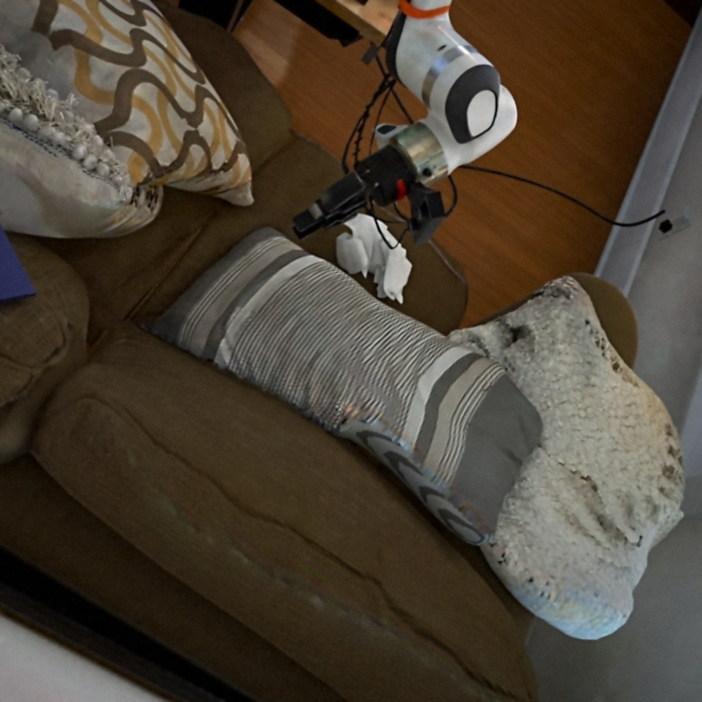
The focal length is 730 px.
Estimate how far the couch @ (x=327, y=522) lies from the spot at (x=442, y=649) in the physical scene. 188 millimetres.
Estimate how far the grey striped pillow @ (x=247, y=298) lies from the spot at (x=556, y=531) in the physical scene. 599 millimetres.
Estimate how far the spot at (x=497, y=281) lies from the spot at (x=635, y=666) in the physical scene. 1170 millimetres.
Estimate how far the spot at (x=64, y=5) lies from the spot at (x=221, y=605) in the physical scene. 773 millimetres.
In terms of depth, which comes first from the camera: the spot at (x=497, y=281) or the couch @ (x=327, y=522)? The couch @ (x=327, y=522).
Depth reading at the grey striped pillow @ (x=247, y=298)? 1190 millimetres.
